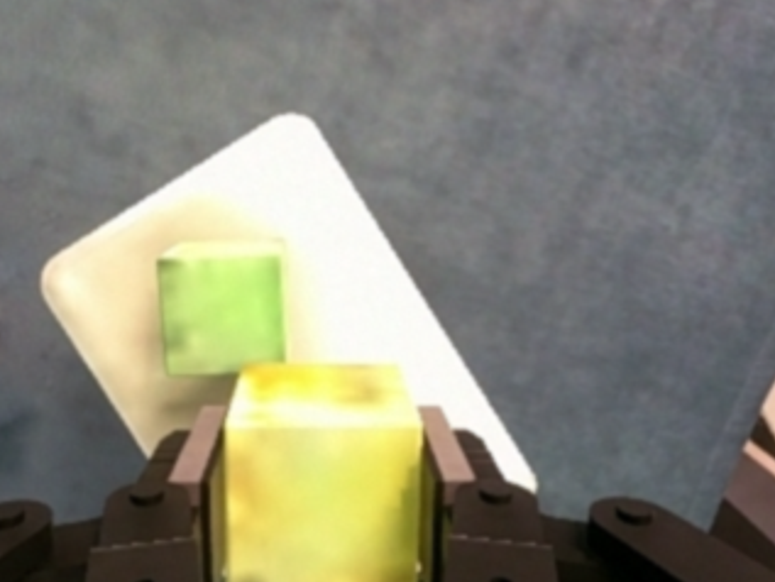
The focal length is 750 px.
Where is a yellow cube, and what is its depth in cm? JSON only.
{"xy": [353, 497], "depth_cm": 13.2}
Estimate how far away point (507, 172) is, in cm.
37.1
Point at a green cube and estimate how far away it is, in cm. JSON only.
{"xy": [209, 324], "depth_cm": 21.3}
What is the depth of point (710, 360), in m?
0.40
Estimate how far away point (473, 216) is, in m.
0.38
